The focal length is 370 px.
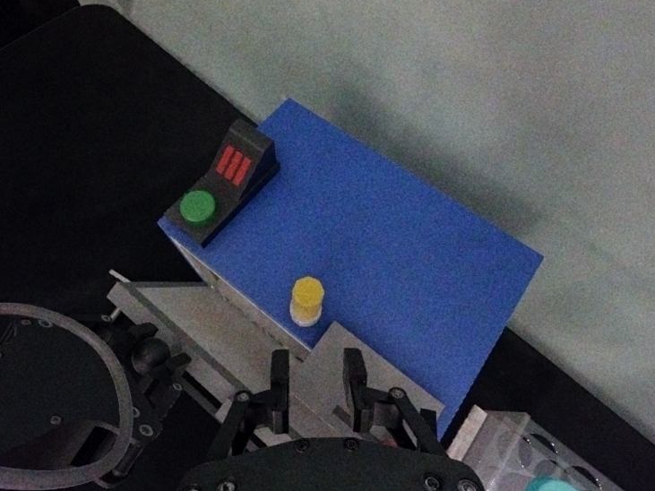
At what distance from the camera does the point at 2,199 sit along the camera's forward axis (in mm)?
432

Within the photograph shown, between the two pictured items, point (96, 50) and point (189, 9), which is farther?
point (96, 50)

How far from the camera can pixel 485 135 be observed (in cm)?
27.9

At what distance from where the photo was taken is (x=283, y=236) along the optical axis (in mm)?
263

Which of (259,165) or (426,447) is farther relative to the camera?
(259,165)

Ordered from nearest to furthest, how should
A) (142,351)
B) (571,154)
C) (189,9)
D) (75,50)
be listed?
(142,351) → (571,154) → (189,9) → (75,50)

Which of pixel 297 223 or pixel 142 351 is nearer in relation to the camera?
pixel 142 351

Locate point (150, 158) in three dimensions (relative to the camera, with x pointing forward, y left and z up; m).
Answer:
(0.470, 0.231, 0.114)

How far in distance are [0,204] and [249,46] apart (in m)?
0.358

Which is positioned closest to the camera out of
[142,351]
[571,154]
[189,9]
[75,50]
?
[142,351]

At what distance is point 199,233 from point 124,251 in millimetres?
228

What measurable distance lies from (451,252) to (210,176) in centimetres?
17.9

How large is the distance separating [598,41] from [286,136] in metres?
0.196

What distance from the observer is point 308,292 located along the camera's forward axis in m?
0.201

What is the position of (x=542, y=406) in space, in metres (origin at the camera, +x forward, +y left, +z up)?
(0.395, -0.213, -0.161)

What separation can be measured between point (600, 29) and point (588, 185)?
9.8 cm

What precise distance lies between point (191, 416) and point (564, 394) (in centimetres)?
37.6

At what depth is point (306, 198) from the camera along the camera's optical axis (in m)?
0.276

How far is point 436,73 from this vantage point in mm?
268

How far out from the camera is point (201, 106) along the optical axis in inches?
19.99

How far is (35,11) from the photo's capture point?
0.649 meters

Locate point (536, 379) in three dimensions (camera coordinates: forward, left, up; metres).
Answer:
(0.404, -0.212, -0.138)

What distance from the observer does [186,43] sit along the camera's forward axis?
49.5cm
